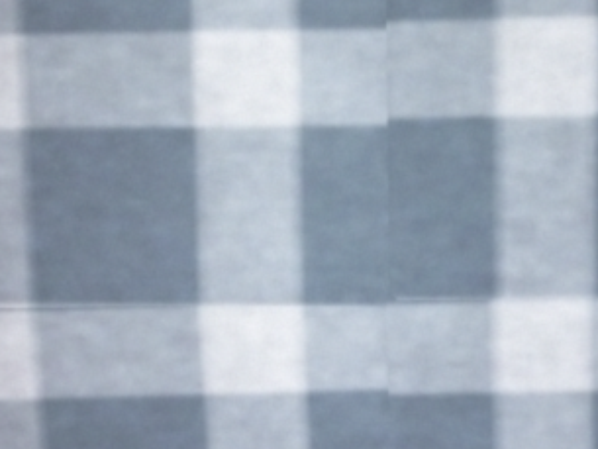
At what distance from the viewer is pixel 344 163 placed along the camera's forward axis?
0.190 metres

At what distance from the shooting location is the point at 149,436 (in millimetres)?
198

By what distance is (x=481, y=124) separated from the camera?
18.7 centimetres

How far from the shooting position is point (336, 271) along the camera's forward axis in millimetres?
192

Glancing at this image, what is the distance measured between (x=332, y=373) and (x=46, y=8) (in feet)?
0.223

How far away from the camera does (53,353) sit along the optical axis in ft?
0.652

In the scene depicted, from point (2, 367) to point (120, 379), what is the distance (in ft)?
0.060

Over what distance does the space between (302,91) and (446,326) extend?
40mm

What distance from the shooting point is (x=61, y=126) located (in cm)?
19.5

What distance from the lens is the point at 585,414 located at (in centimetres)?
18.9

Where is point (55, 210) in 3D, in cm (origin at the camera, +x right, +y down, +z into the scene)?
(-3.6, -0.2, 19.6)

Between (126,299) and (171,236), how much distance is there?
12 mm

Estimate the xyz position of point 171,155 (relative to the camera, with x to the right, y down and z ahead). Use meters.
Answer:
(-0.019, -0.010, 0.193)

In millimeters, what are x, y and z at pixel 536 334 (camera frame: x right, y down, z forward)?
(35, 16, 189)

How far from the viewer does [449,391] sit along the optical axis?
0.192 metres

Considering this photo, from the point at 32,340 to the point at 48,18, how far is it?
4.8 centimetres

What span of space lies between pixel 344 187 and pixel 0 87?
0.053 metres

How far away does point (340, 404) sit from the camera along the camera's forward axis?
0.194m
